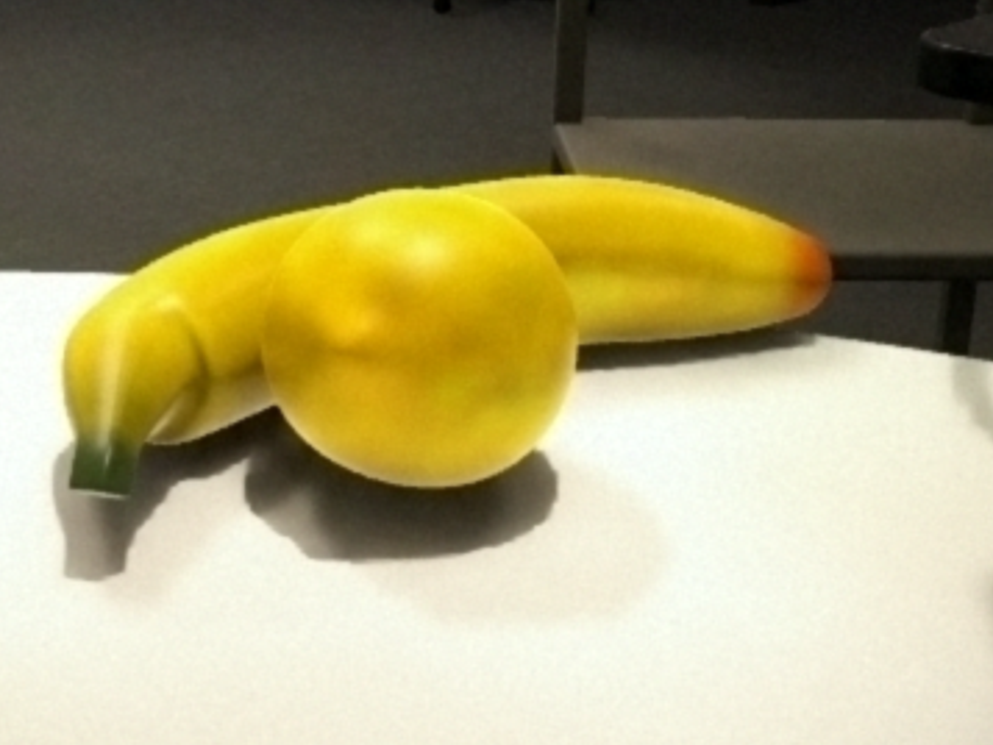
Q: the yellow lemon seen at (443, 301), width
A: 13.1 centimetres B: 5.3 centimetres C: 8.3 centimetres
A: B: 5.3 centimetres
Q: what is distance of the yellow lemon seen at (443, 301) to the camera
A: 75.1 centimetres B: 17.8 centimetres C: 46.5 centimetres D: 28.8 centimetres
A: D: 28.8 centimetres
